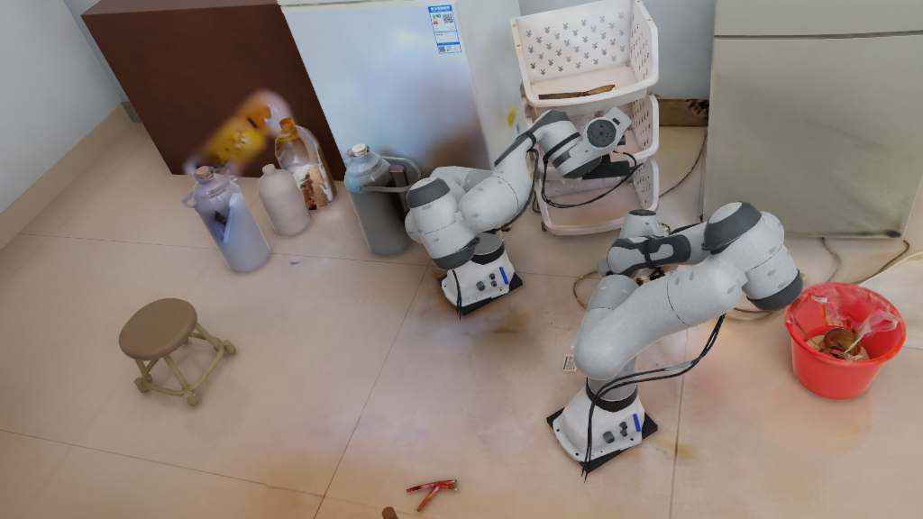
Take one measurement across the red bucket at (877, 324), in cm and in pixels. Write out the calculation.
Actual size ≈ 26.5 cm
Edge pixels: (798, 380), (875, 292)
Apparent size = √((875 - 798)² + (380 - 292)²) = 117 px
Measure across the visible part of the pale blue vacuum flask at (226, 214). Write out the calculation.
Actual size ≈ 38.7 cm
Edge pixels: (195, 171), (263, 264)
Apparent size = √((263 - 195)² + (264 - 171)²) = 115 px
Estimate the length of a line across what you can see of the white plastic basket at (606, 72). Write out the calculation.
Actual size ≈ 34.9 cm
Edge pixels: (520, 70), (657, 45)
Apparent size = √((657 - 520)² + (70 - 45)²) = 139 px
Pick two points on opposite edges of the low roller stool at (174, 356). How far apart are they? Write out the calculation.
Actual size ≈ 27.3 cm
Edge pixels: (132, 316), (202, 383)
Apparent size = √((202 - 132)² + (383 - 316)²) = 97 px
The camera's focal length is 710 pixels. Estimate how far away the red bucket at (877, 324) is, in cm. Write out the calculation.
Distance = focal length × actual size / apparent size = 710 × 26.5 / 117 = 160.8 cm
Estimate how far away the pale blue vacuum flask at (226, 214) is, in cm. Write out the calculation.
Distance = focal length × actual size / apparent size = 710 × 38.7 / 115 = 238.9 cm
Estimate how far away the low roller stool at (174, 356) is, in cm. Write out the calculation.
Distance = focal length × actual size / apparent size = 710 × 27.3 / 97 = 199.8 cm
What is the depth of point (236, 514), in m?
1.730
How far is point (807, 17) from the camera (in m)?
1.574
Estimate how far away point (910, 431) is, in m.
1.566
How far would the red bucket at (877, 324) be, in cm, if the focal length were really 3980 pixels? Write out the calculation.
Distance = focal length × actual size / apparent size = 3980 × 26.5 / 117 = 901.5 cm
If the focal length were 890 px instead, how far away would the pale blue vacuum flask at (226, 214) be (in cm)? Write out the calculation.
Distance = focal length × actual size / apparent size = 890 × 38.7 / 115 = 299.5 cm
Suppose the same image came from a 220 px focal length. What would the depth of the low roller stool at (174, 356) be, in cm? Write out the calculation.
Distance = focal length × actual size / apparent size = 220 × 27.3 / 97 = 61.9 cm
